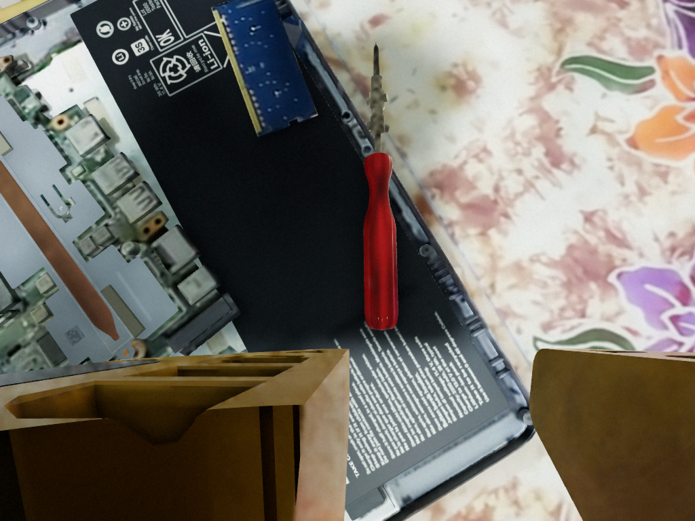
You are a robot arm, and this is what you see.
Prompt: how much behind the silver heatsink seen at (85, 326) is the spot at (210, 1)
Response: 25 mm

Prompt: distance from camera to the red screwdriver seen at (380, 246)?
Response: 152 mm

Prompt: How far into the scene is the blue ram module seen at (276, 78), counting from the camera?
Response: 170 mm

